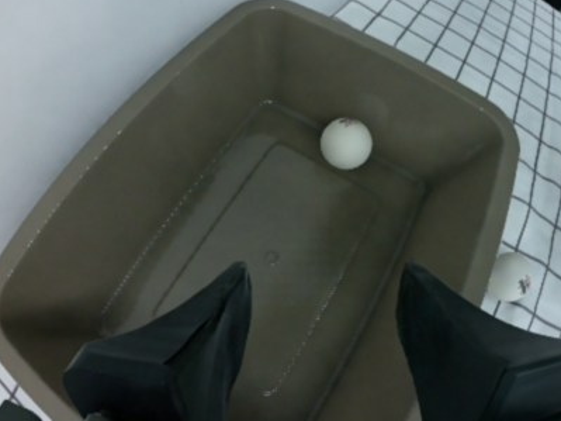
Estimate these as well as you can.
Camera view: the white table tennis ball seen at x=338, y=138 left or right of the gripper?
right

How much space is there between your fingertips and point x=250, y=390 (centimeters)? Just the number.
14.8

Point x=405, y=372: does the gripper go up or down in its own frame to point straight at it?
down

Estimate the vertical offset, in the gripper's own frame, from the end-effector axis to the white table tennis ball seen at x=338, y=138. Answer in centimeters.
up by 1.7

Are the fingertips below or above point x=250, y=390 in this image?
above

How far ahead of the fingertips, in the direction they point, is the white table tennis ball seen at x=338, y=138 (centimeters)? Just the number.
15.8

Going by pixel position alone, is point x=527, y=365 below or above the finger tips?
below

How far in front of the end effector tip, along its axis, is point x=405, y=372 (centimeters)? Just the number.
2.5

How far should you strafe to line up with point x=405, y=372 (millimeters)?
right by 40

